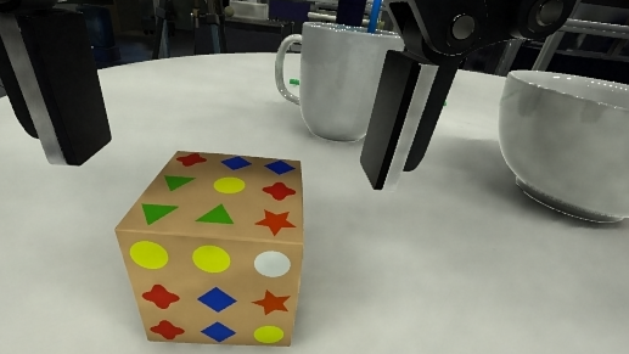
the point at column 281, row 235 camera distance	8.6 cm
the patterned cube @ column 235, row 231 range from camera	8.5 cm
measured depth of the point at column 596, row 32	137.4 cm
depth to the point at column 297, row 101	33.1 cm
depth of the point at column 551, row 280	16.9 cm
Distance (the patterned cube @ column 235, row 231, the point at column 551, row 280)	17.8 cm
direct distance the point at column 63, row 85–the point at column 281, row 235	6.8 cm
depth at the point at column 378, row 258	16.4 cm
